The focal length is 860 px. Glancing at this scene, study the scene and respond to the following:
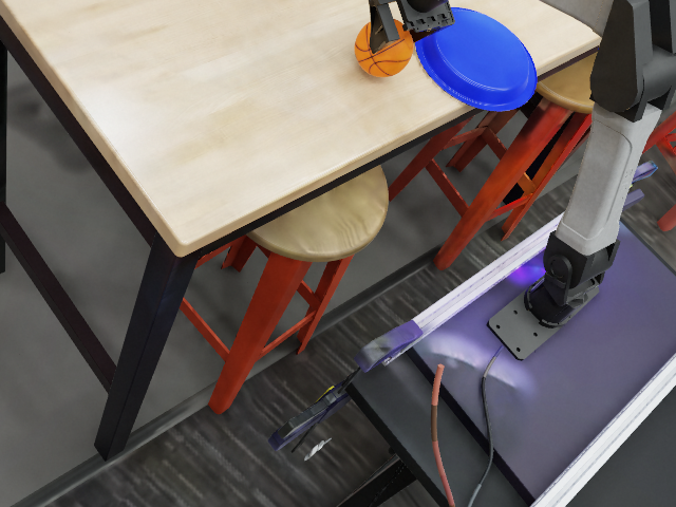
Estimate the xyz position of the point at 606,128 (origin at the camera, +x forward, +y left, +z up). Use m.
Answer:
(0.989, -0.308, 0.144)

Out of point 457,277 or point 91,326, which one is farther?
point 457,277

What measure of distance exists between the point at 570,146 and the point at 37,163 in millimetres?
1384

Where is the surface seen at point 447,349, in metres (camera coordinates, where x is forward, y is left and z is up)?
(1.125, -0.143, -0.125)

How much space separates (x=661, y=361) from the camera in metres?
1.233

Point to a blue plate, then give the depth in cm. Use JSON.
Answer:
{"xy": [457, 54], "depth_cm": 138.6}

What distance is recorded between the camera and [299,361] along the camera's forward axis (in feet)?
7.139

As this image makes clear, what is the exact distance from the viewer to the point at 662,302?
1295 millimetres

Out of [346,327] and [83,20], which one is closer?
[83,20]

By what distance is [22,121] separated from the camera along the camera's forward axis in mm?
2264

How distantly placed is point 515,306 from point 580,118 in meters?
1.159

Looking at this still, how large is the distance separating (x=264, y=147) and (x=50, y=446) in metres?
1.032

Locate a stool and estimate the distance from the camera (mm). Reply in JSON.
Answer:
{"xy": [536, 133], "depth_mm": 2050}

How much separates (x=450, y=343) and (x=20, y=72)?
5.566ft

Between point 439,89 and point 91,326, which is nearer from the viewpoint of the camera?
point 439,89

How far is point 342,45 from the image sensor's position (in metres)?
1.346

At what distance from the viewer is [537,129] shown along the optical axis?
2.043 m

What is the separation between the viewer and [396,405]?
3.554 feet

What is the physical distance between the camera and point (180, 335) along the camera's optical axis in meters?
2.107
